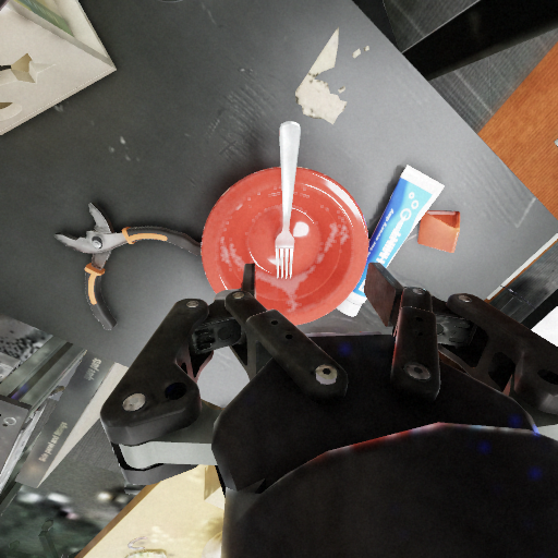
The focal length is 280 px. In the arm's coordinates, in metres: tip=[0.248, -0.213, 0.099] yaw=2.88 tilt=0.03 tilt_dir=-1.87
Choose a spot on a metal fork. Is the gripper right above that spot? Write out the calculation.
Metal fork: at (288, 142)
Where the gripper would land: (289, 221)
Offset right in the image ≈ -0.006 m
Offset up in the image ≈ 0.075 m
Image right, in the arm's axes = (cos(yaw), sin(yaw)) = (cos(2.88), sin(2.88)) = (-0.966, 0.259)
Image up, in the arm's axes = (-sin(yaw), cos(yaw)) = (-0.259, -0.966)
Move = offset right * image right + offset up * image up = -0.006 * (-0.966, 0.259) + 0.075 * (-0.259, -0.966) = (-0.014, -0.074) m
Goal = tip + move = (0.248, -0.213) + (-0.014, -0.074) = (0.234, -0.287) m
Distance to move = sqrt((-0.014)^2 + (-0.074)^2) = 0.075 m
Lined up (within 0.02 m)? 0.075 >= 0.02, so no
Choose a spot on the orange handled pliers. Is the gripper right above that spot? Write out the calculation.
Orange handled pliers: at (97, 243)
Where the gripper would land: (289, 221)
Offset right in the image ≈ -0.214 m
Offset up in the image ≈ -0.030 m
Image right, in the arm's axes = (cos(yaw), sin(yaw)) = (cos(2.88), sin(2.88)) = (-0.966, 0.259)
Image up, in the arm's axes = (-sin(yaw), cos(yaw)) = (-0.259, -0.966)
Move = offset right * image right + offset up * image up = -0.214 * (-0.966, 0.259) + (-0.030) * (-0.259, -0.966) = (0.214, -0.026) m
Goal = tip + move = (0.248, -0.213) + (0.214, -0.026) = (0.462, -0.239) m
Distance to move = sqrt(0.214^2 + (-0.026)^2) = 0.216 m
Lined up (within 0.02 m)? 0.216 >= 0.02, so no
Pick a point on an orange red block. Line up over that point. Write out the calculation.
Orange red block: at (445, 223)
Where the gripper would land: (289, 221)
Offset right in the image ≈ 0.180 m
Offset up in the image ≈ -0.004 m
Image right, in the arm's axes = (cos(yaw), sin(yaw)) = (cos(2.88), sin(2.88)) = (-0.966, 0.259)
Image up, in the arm's axes = (-sin(yaw), cos(yaw)) = (-0.259, -0.966)
Move = offset right * image right + offset up * image up = 0.180 * (-0.966, 0.259) + (-0.004) * (-0.259, -0.966) = (-0.173, 0.050) m
Goal = tip + move = (0.248, -0.213) + (-0.173, 0.050) = (0.075, -0.163) m
Distance to move = sqrt((-0.173)^2 + 0.050^2) = 0.180 m
Lined up before the move (within 0.02 m)? 0.180 >= 0.02, so no
